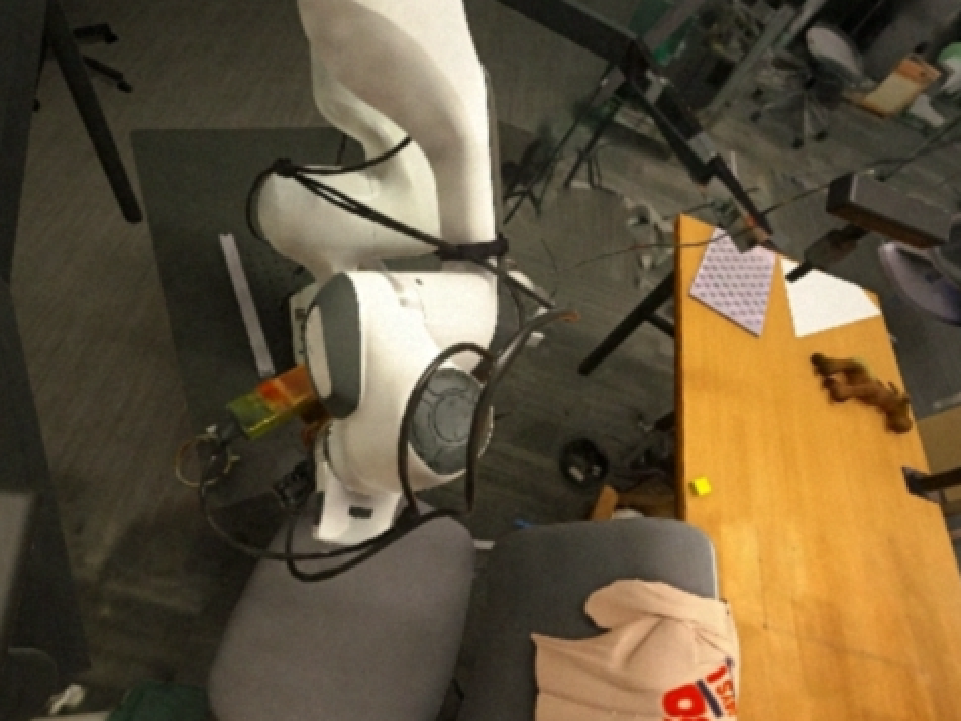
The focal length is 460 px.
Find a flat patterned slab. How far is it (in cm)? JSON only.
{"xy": [721, 267], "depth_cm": 113.6}
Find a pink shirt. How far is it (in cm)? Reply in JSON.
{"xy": [632, 683], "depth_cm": 58.6}
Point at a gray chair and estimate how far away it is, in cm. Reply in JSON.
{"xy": [336, 669], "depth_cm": 87.9}
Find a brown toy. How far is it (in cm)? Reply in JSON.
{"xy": [877, 394], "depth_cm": 102.4}
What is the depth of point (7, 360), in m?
0.361
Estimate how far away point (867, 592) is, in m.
0.832
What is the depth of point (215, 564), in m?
1.368
